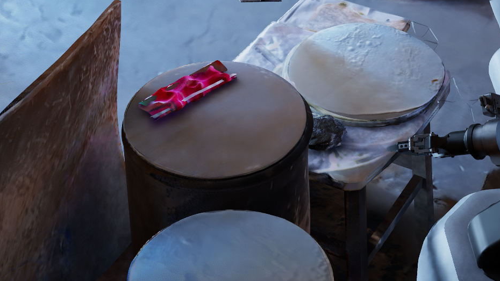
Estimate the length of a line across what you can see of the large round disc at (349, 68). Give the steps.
Physical size ≈ 38.2 cm
Edge pixels: (288, 61), (444, 81)
Apparent size = sqrt((444 - 288)^2 + (81 - 61)^2) = 157 px
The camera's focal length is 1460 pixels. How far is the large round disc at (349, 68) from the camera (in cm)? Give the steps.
Distance = focal length * physical size / apparent size = 1460 * 38.2 / 157 = 355.2 cm
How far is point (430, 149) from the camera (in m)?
2.922
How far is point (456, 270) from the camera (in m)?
3.490
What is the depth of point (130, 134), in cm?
304.0
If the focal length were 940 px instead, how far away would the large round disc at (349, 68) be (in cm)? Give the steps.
Distance = focal length * physical size / apparent size = 940 * 38.2 / 157 = 228.7 cm
